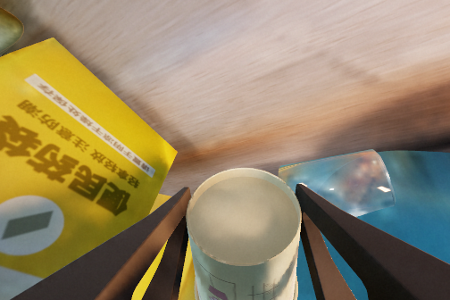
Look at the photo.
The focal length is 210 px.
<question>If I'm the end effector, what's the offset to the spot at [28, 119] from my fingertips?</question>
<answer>Left: 5.0 inches / up: 1.2 inches / forward: 1.2 inches</answer>
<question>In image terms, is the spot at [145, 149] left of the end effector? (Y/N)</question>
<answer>Y</answer>
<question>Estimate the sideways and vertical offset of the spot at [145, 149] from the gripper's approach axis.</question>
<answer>Left: 3.4 inches / down: 0.8 inches</answer>
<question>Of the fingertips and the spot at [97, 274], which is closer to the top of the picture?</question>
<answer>The fingertips</answer>
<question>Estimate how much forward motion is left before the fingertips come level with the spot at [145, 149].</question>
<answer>3.3 inches</answer>
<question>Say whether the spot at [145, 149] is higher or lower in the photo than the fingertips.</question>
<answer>Higher</answer>
